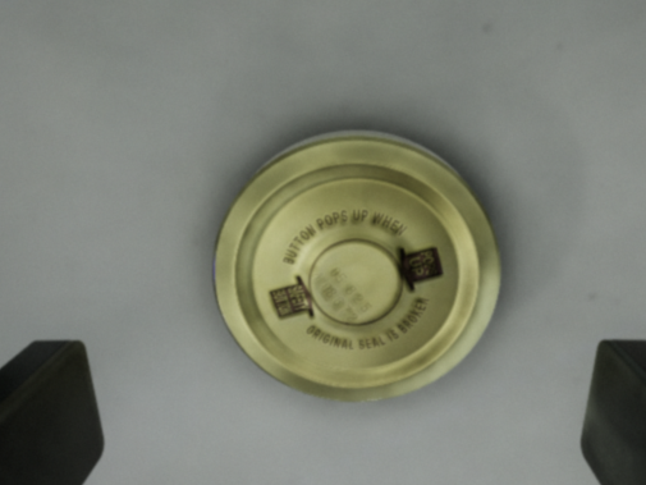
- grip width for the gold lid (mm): 64
